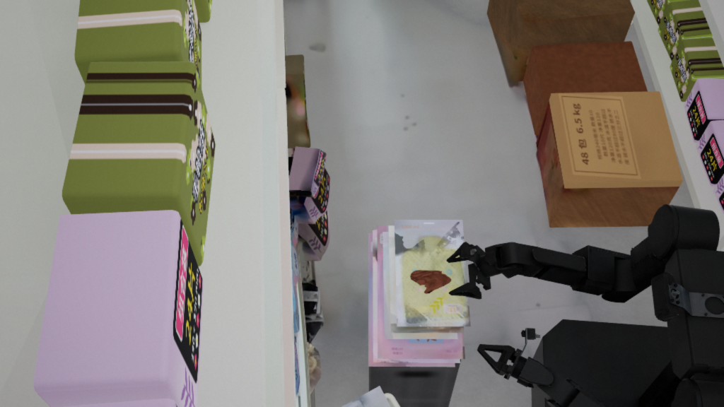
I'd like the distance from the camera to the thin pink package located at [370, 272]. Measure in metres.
2.38 m

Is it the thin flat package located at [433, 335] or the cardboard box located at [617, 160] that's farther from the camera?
the cardboard box

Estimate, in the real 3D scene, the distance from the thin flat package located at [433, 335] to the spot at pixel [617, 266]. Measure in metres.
0.51 m

